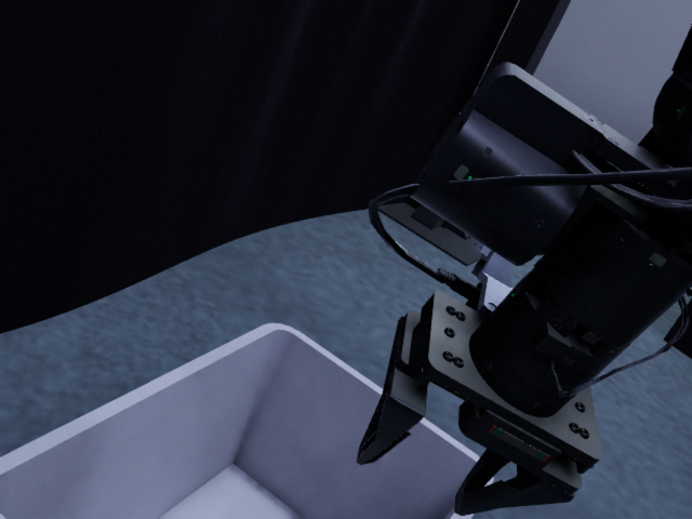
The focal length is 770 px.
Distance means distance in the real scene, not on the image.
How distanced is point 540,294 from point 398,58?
119.8cm

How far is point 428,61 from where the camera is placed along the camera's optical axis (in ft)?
5.202

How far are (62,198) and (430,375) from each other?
63.3 centimetres

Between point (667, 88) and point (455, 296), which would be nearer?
point (667, 88)

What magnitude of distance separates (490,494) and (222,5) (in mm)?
719

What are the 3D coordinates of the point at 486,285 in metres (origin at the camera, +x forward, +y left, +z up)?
(0.426, -0.078, -0.015)

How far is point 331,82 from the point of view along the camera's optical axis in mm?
1338

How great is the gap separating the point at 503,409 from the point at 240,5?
76.4 centimetres

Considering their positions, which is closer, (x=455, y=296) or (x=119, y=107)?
(x=119, y=107)

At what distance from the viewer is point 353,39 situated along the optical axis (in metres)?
1.318

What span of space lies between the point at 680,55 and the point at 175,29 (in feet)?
2.118

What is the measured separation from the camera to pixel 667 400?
149.0cm

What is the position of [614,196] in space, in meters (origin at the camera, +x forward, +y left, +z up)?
(0.324, -0.113, 0.027)

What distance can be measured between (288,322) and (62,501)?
0.613 meters

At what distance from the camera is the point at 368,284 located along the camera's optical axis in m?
1.413

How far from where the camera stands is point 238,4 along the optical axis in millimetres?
978

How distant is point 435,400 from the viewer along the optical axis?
1159mm

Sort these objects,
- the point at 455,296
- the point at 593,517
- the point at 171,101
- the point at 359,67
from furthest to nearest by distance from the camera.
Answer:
1. the point at 455,296
2. the point at 359,67
3. the point at 593,517
4. the point at 171,101

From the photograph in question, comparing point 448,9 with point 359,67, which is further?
point 448,9

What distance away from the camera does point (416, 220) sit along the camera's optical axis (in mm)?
1793

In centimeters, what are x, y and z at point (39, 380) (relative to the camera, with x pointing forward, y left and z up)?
(86.9, 34.6, -13.6)

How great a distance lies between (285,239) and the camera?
4.732 ft

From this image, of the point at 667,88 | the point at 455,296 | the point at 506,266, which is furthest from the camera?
the point at 455,296
